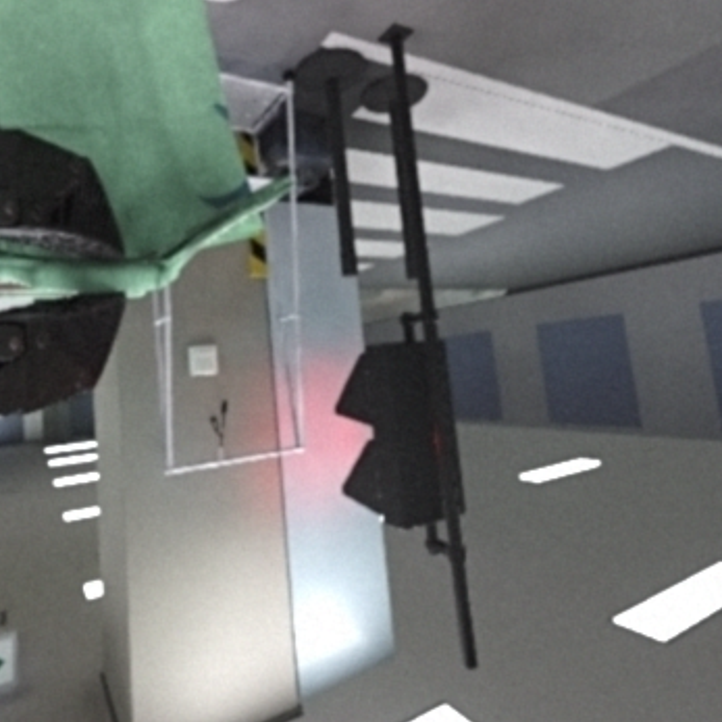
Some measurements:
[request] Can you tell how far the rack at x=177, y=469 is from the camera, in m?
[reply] 1.76
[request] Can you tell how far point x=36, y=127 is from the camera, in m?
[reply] 0.23
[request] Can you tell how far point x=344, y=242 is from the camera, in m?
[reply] 1.94
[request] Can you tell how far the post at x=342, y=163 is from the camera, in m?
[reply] 1.93
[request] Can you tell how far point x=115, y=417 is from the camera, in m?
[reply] 1.94
